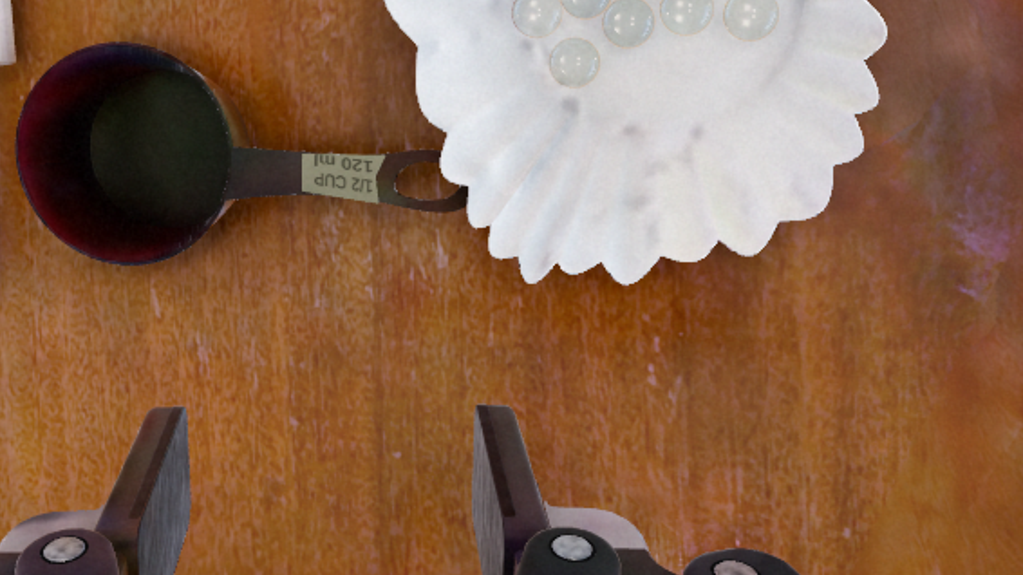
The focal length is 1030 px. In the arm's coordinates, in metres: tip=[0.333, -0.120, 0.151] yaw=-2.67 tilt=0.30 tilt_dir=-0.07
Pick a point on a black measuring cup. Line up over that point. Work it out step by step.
Black measuring cup: at (141, 192)
Going straight down, the gripper lands at: (498, 250)
Gap right in the image ~ -0.143 m
Gap up in the image ~ 0.017 m
Image right, in the arm's axes = (cos(yaw), sin(yaw)) = (cos(-2.67), sin(-2.67)) = (-0.891, -0.454)
Image up, in the arm's axes = (-sin(yaw), cos(yaw)) = (0.454, -0.891)
Move = gap right * image right + gap up * image up = -0.143 * (-0.891, -0.454) + 0.017 * (0.454, -0.891) = (0.135, 0.050) m
New position = tip + move = (0.333, -0.120) + (0.135, 0.050) = (0.468, -0.070) m
Length of the move = sqrt(0.135**2 + 0.050**2) = 0.144 m
Lined up to begin with (within 0.02 m)? 0.144 >= 0.02, so no
